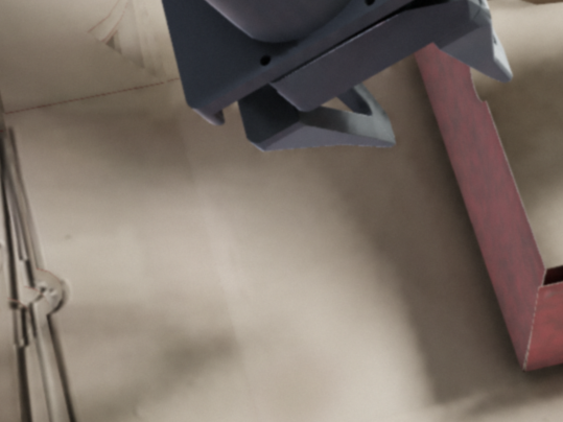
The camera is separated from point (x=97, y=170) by 1.024 meters.
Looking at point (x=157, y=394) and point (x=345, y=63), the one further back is point (x=157, y=394).
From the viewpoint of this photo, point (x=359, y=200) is 1.012 meters away.
